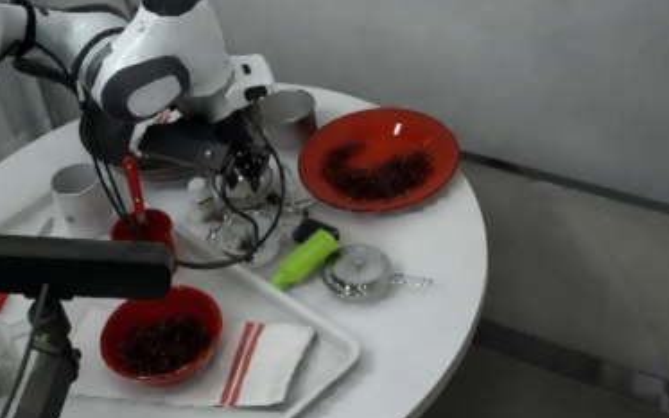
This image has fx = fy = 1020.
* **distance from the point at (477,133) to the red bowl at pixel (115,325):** 0.79 metres
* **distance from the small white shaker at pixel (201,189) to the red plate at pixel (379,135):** 0.33 metres
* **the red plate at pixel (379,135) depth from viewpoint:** 1.71 metres
